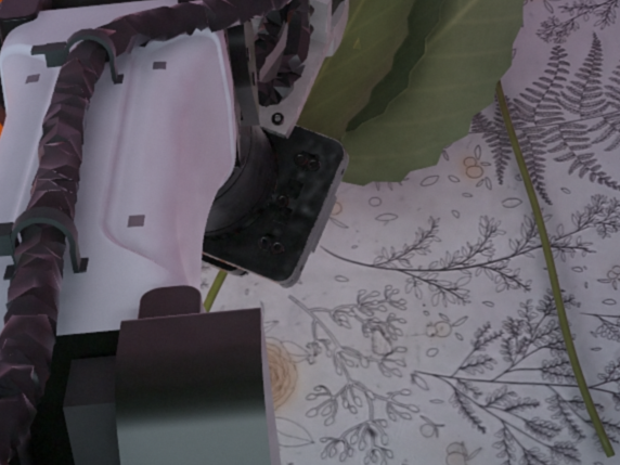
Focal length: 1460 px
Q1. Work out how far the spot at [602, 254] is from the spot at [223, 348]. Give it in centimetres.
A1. 53.5 cm

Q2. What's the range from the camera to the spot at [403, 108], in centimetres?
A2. 72.4 cm

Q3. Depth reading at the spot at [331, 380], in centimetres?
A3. 73.8 cm

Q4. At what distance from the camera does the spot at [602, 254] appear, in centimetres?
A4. 76.2 cm

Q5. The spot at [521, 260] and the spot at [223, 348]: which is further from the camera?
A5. the spot at [521, 260]

